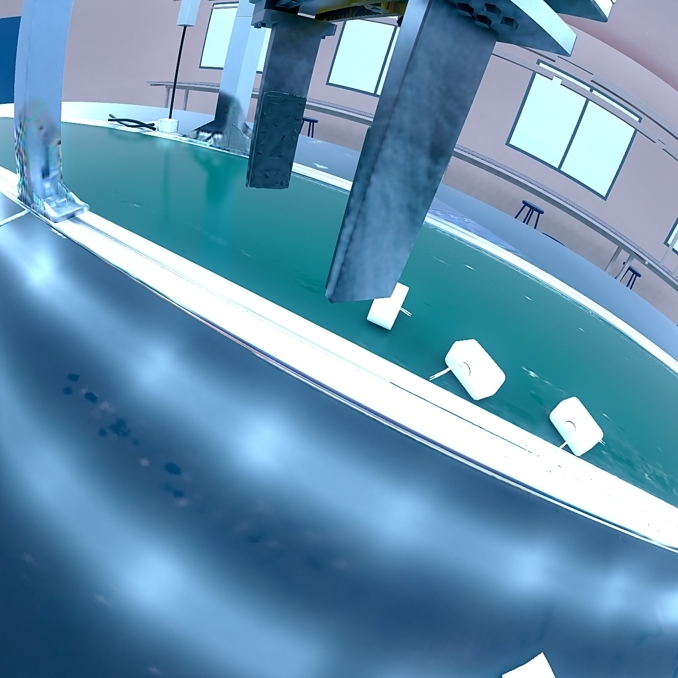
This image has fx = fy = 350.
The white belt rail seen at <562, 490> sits 6 inches from the camera.
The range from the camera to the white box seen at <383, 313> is 9 inches.
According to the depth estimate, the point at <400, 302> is 9 inches from the camera.
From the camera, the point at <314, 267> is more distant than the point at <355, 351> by 3 inches.
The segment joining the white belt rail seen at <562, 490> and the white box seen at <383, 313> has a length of 6 inches.
